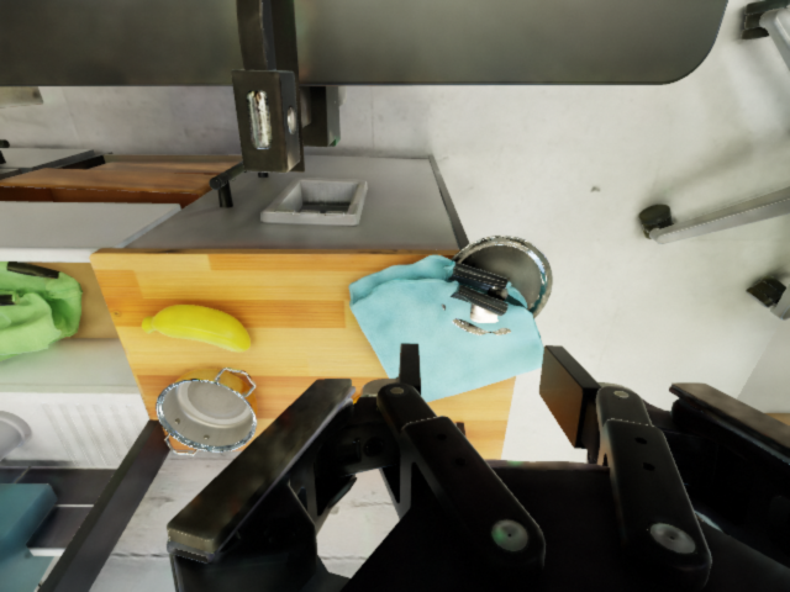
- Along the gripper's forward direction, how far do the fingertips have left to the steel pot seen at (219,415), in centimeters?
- About 24.0 cm.
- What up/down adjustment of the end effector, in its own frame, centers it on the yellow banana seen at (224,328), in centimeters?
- Down by 5.8 cm.
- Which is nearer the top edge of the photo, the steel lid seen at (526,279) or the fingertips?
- The steel lid seen at (526,279).
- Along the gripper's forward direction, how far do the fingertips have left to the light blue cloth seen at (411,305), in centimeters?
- About 20.4 cm.
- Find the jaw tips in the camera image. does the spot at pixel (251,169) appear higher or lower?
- Higher.
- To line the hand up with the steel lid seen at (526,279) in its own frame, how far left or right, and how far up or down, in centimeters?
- Right by 7.6 cm and down by 1.4 cm.
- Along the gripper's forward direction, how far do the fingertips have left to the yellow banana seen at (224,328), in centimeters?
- About 18.9 cm.
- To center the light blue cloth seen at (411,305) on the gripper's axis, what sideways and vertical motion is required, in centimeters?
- Left by 2.3 cm and down by 4.0 cm.
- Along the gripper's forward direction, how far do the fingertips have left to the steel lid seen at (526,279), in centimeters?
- About 19.9 cm.
